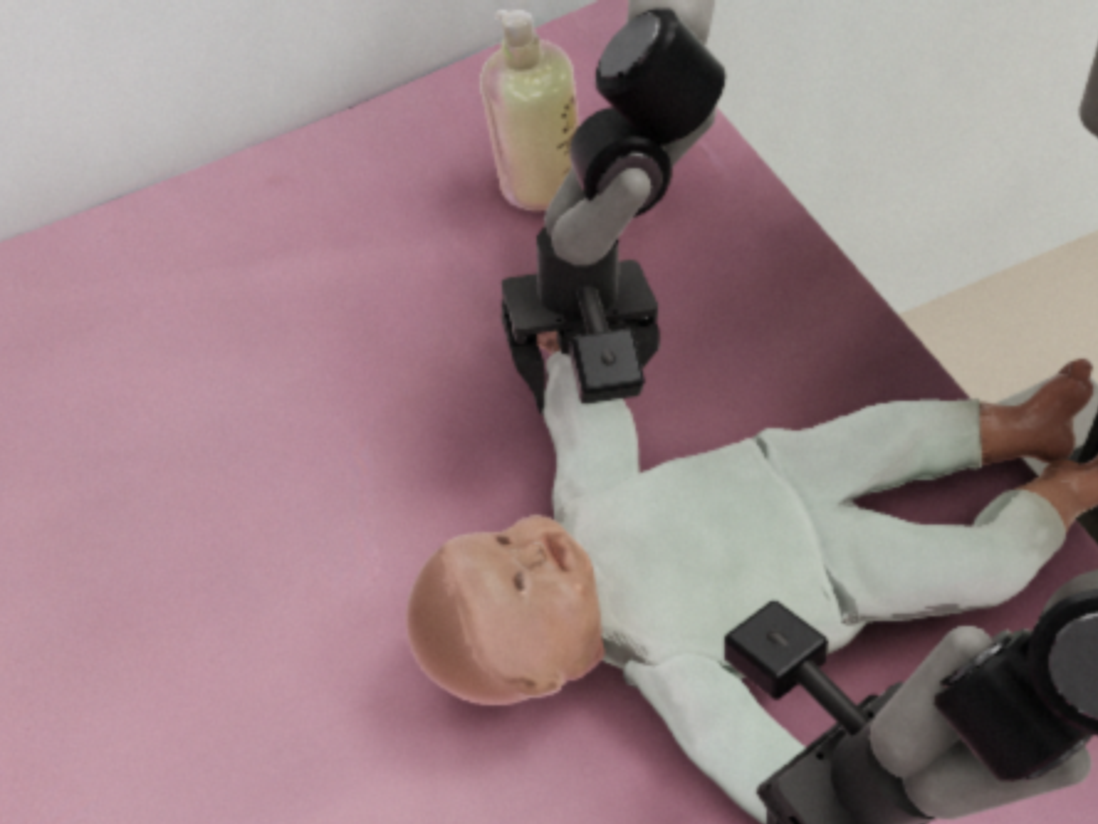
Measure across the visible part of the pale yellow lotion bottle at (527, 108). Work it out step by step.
Physical span ≈ 7.6 cm
Endpoints: (487, 114), (575, 102)
Span in pixels = √((575 − 487)² + (114 − 102)²) = 89 px
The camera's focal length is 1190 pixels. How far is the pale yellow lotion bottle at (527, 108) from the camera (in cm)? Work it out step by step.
Distance = focal length × physical span / span in pixels = 1190 × 7.6 / 89 = 101.6 cm
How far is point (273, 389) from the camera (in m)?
1.028
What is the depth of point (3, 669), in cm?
91.5
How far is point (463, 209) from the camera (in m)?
1.113
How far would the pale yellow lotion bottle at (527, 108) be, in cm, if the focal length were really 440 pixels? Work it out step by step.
Distance = focal length × physical span / span in pixels = 440 × 7.6 / 89 = 37.6 cm
